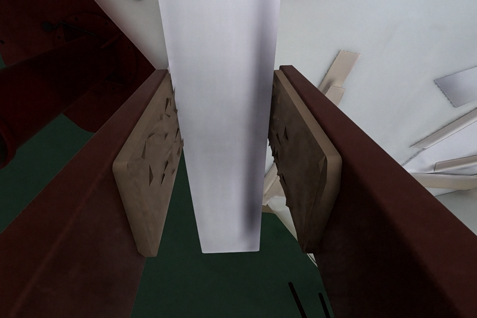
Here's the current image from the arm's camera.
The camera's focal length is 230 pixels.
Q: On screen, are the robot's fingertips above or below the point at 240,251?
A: In the image, the robot's fingertips are above the point at 240,251.
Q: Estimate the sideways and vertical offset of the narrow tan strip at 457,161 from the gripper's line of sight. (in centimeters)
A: 28.7 cm to the right and 15.3 cm down in the gripper's frame.
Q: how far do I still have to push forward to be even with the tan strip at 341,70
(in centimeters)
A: Around 15.9 cm forward.
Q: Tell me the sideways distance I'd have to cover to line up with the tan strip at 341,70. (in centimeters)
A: Roughly 11.6 cm to the right.
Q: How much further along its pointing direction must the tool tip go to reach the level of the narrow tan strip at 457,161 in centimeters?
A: 15.7 cm from the fingertips.
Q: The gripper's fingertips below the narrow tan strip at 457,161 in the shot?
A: No.
